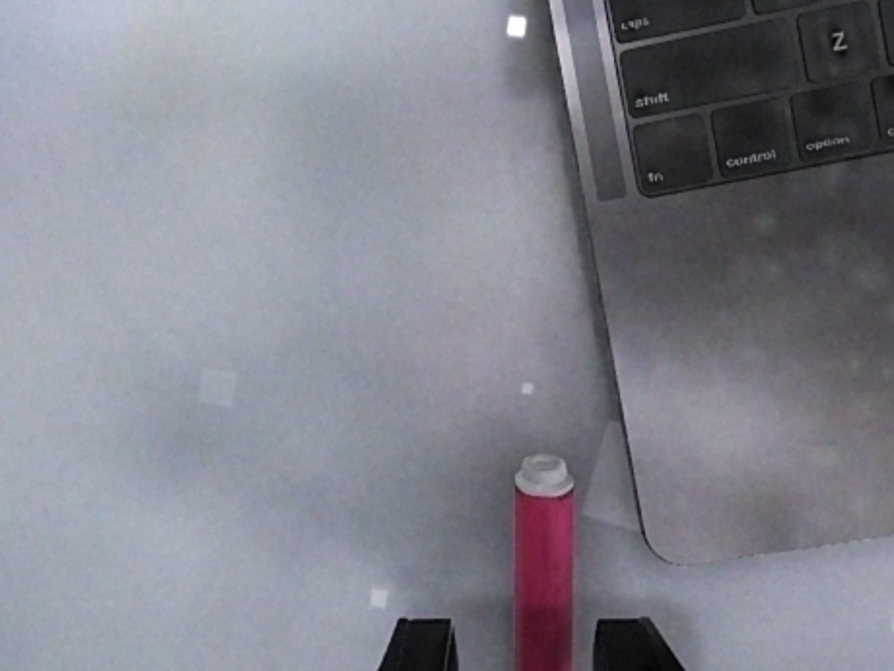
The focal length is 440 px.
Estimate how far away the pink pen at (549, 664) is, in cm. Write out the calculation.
Actual size ≈ 1.4 cm
Opposite edges: (513, 664), (572, 664)
Apparent size = 572 - 513 = 59 px
Distance from the camera = focal length * actual size / apparent size = 440 * 1.4 / 59 = 10.4 cm
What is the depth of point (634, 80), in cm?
10.4
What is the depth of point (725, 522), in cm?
10.5
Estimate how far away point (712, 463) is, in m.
0.10
